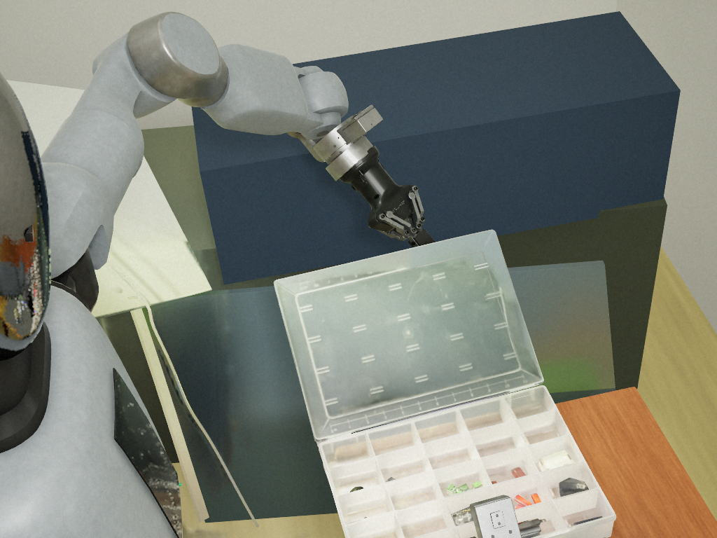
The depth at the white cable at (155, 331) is 6.1 feet.
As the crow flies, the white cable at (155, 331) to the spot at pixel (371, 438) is 1.9 feet.
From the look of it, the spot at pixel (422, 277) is 5.0 feet from the camera.
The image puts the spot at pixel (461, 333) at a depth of 4.9 feet.
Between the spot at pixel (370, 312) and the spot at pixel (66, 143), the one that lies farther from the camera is the spot at pixel (370, 312).
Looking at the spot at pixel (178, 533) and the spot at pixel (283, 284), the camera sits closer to the spot at pixel (178, 533).
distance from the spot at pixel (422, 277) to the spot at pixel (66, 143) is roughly 2.1 feet
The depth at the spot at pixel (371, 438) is 4.7 feet.
